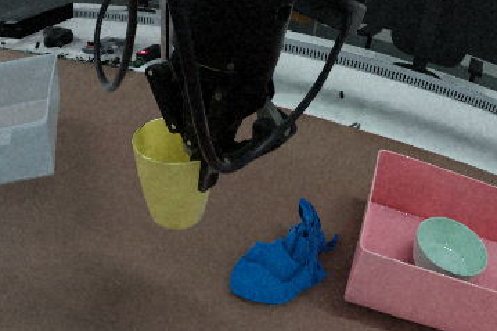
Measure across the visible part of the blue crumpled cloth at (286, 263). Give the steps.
True span: about 8.2 cm
Endpoints: (266, 242), (309, 286)
Apparent span = sqrt((309 - 266)^2 + (286 - 242)^2) = 62 px
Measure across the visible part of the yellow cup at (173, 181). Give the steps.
True span: about 10.5 cm
Endpoints: (153, 120), (188, 227)
Apparent span = sqrt((188 - 153)^2 + (227 - 120)^2) = 113 px
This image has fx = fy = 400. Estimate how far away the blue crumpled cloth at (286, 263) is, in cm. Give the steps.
Depth = focal length * true span / apparent span = 400 * 8.2 / 62 = 52.9 cm
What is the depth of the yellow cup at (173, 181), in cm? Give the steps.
Depth = focal length * true span / apparent span = 400 * 10.5 / 113 = 37.2 cm
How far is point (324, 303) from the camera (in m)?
0.49
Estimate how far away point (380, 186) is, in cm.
63.1
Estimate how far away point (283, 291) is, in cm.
48.8
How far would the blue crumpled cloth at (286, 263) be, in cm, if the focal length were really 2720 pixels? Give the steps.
Depth = focal length * true span / apparent span = 2720 * 8.2 / 62 = 359.7 cm
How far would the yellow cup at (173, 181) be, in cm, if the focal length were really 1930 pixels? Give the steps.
Depth = focal length * true span / apparent span = 1930 * 10.5 / 113 = 179.3 cm
